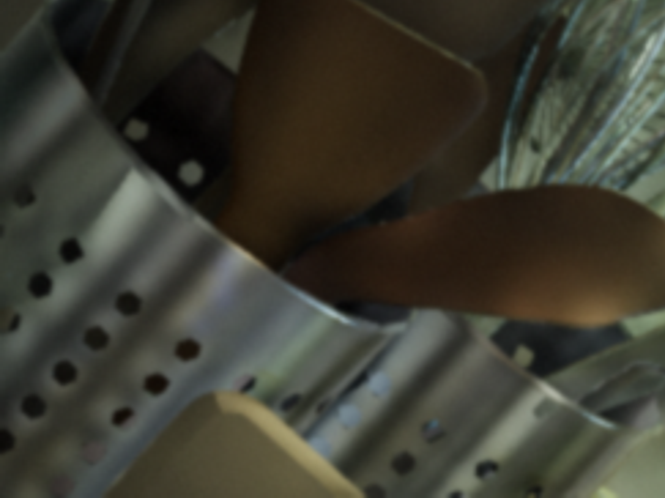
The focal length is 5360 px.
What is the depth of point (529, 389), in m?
1.379
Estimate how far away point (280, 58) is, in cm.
132.3
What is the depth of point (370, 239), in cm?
133.4
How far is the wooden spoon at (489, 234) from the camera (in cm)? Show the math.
Physical span: about 3.2 cm
Edge pixels: (489, 191), (489, 316)
Span in pixels = 316 - 191 = 125 px
Distance = focal length * physical span / span in pixels = 5360 * 3.2 / 125 = 137.2 cm
